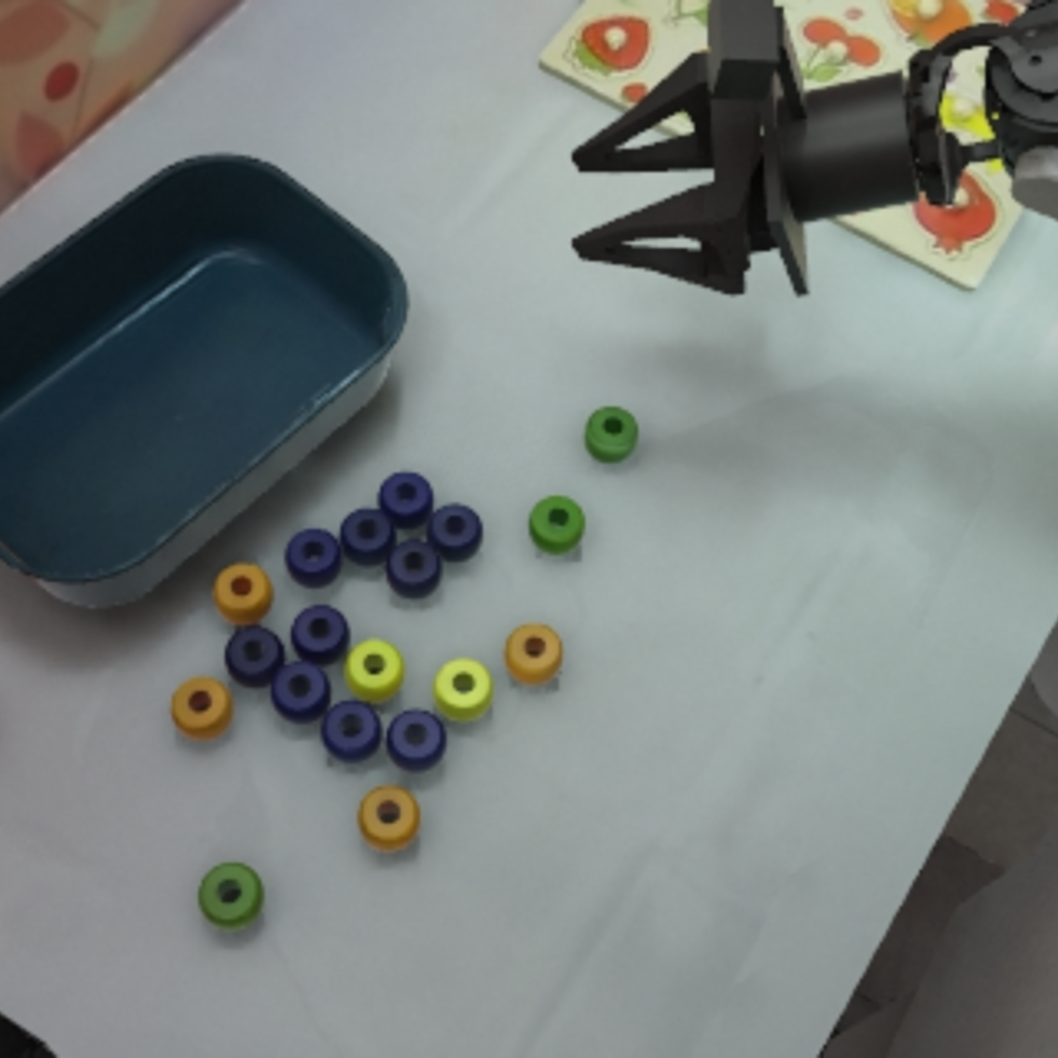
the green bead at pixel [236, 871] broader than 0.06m nope
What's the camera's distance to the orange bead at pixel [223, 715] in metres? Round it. 0.66m or so.
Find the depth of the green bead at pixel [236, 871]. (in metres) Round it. Roughly 0.63m from the viewpoint.
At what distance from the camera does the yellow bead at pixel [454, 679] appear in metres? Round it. About 0.68m.
